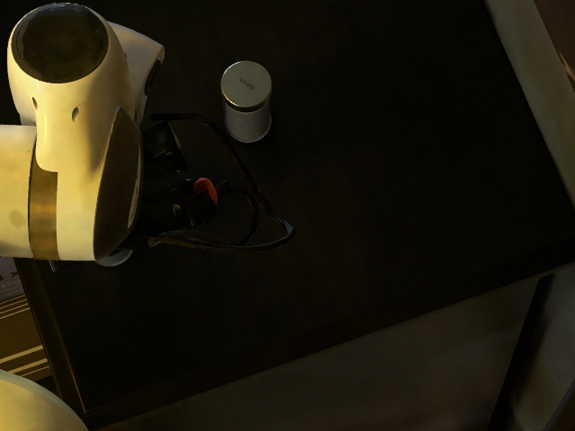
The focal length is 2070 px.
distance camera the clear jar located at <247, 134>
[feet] 6.1 ft
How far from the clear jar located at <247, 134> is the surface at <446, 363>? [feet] 1.4 ft
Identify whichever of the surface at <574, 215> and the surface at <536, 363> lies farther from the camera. the surface at <536, 363>
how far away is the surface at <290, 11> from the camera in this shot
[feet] 6.4 ft
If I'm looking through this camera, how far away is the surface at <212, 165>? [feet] 6.2 ft
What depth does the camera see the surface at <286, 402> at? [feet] 6.8 ft
